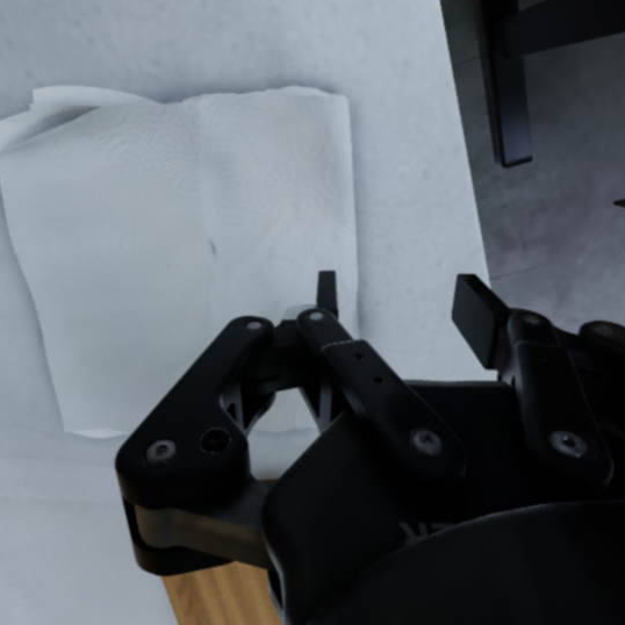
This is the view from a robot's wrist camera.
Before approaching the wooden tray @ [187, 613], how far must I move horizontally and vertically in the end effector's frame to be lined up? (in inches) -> left 5.6; down 12.9
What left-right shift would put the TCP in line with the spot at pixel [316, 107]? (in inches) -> left 1.3
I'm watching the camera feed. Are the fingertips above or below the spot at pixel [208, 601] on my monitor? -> above
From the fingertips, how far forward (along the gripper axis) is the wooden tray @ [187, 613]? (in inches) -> 2.1
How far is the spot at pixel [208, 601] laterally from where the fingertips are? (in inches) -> left 5.0
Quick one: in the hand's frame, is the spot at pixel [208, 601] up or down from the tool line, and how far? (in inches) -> down 13.1
